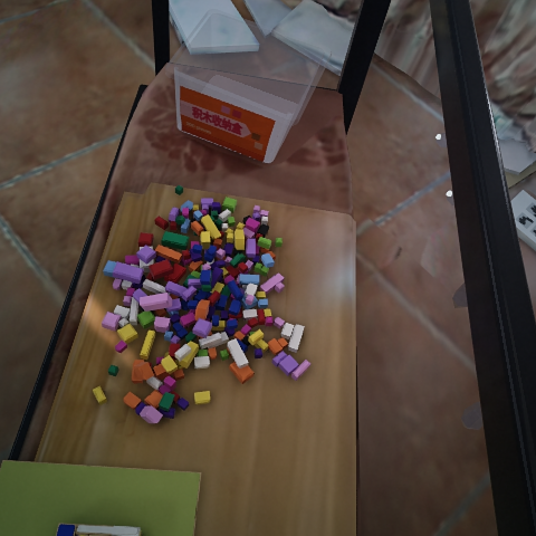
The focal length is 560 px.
Does the translucent plastic storage box measure wider than 10cm across? Reply YES or NO.
=> YES.
Depth of the translucent plastic storage box from the viewer? Report lengths in centimeters. Number only.
=> 76.9
